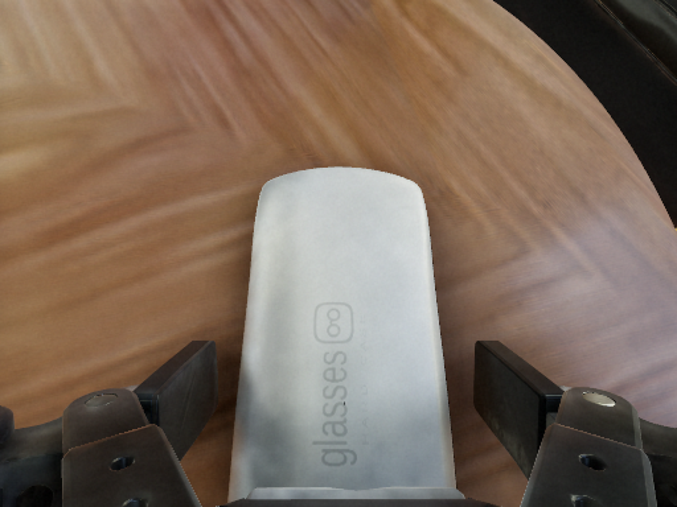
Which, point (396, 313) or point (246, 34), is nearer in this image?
point (396, 313)

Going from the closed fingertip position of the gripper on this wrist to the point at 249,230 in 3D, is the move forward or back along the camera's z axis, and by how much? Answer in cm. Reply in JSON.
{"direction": "forward", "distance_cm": 2.3}

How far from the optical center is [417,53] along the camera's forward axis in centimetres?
18.7

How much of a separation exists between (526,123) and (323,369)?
149 mm

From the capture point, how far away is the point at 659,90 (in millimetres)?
1010

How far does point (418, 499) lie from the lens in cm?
4.9

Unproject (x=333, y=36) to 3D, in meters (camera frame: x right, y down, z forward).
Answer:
(-0.002, -0.112, 0.190)

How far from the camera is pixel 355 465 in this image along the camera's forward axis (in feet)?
0.294

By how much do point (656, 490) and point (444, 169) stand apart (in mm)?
124

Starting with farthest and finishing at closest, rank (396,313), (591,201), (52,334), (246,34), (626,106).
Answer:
(626,106)
(246,34)
(591,201)
(52,334)
(396,313)

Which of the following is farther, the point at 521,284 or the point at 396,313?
the point at 521,284

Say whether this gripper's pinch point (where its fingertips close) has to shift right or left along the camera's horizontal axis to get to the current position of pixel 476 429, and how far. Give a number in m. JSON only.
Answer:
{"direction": "right", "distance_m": 0.044}

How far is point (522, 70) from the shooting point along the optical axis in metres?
0.184

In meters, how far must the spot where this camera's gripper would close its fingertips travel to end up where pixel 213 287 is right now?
0.056

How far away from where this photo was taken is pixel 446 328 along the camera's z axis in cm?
13.5

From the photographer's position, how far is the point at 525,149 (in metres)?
0.166

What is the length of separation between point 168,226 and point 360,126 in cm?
9.4

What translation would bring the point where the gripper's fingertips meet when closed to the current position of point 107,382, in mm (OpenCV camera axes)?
(-81, 8, 0)

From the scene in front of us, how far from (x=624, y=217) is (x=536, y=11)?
1.431m

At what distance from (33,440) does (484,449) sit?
0.120 meters

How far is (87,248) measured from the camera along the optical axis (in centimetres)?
14.4

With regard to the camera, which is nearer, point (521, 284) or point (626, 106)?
point (521, 284)

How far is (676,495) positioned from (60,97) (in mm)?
245

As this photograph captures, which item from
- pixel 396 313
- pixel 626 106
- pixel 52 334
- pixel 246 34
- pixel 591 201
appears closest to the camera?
pixel 396 313

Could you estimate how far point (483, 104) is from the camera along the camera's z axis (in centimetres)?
17.5

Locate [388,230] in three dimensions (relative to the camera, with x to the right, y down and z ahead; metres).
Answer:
(0.016, -0.007, 0.118)

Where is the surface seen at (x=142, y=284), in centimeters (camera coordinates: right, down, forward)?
(-7.4, 1.2, 13.9)
